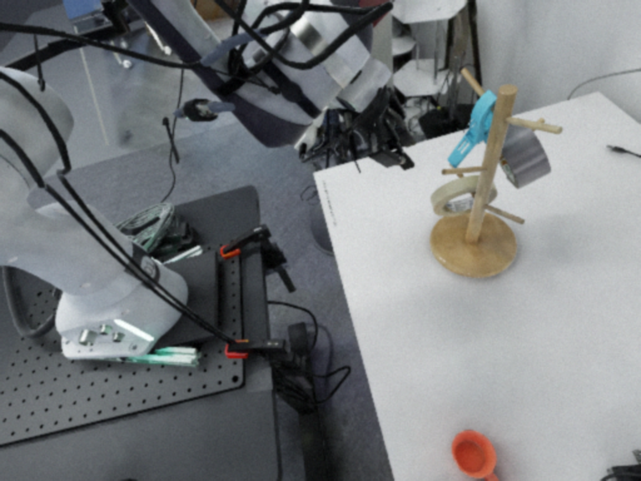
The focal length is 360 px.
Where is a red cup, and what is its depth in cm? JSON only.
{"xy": [472, 455], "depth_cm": 52.8}
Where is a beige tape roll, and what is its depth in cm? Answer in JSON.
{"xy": [463, 208], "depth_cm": 70.6}
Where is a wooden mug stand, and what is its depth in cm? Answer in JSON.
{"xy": [471, 257], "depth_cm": 70.1}
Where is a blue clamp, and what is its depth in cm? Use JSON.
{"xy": [481, 112], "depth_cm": 49.9}
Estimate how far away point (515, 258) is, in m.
0.697
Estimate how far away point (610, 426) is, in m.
0.517
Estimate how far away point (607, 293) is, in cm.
62.5
